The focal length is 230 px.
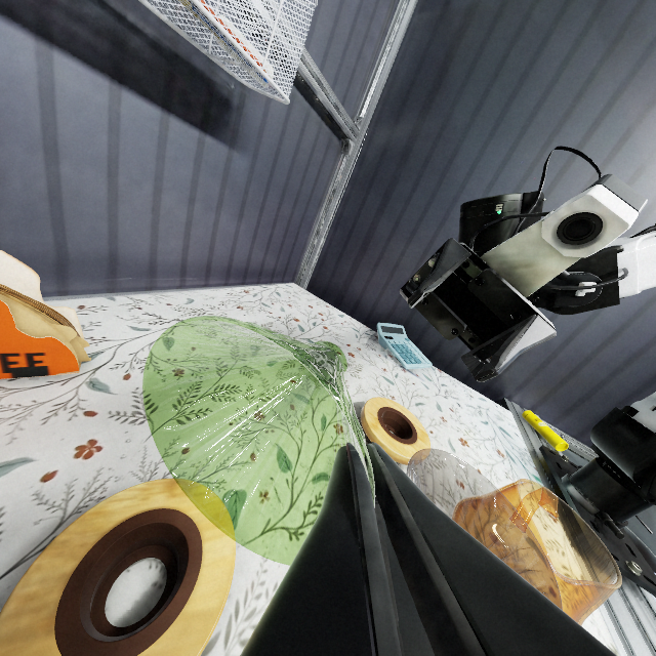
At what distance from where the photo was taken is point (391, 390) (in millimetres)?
442

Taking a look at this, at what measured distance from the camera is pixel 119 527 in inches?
5.48

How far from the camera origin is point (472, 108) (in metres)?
0.546

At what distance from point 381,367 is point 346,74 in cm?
68.9

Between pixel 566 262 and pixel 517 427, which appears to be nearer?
pixel 566 262

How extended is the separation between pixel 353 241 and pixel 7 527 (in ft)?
2.546

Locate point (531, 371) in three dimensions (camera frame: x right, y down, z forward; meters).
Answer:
(0.530, 0.113, 0.600)

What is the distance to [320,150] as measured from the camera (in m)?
0.603

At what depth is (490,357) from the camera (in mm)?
198

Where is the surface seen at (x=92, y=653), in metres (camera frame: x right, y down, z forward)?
(-0.106, 0.147, 0.104)

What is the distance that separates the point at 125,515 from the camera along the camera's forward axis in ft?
0.475

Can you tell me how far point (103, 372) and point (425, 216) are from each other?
28.83 inches

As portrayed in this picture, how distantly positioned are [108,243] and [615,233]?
557 millimetres

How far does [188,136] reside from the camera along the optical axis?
36.6 cm

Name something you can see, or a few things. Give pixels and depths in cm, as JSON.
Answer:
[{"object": "white mesh basket", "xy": [214, 56], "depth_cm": 30.3}, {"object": "light blue desk calculator", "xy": [396, 340], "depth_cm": 60.8}]

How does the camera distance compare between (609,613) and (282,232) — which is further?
(282,232)

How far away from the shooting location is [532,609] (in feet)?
0.087

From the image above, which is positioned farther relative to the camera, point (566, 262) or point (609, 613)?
point (609, 613)
